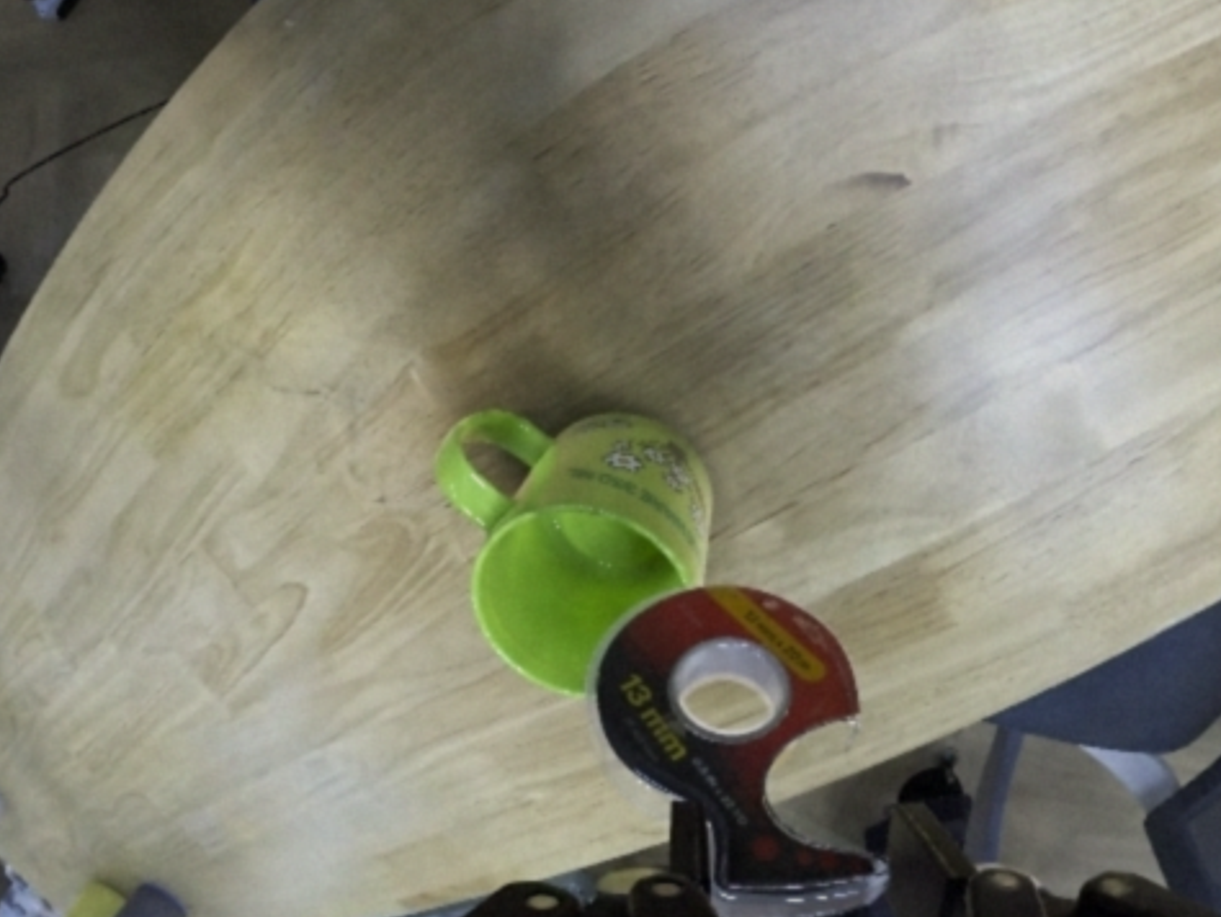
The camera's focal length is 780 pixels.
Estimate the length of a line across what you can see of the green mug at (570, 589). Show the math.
Real size ≈ 11.6 cm
Edge pixels: (568, 695), (574, 423)
Apparent size = √((574 - 568)² + (695 - 423)²) = 272 px
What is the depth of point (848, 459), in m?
0.34
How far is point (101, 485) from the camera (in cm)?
38.8
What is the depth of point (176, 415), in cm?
36.1
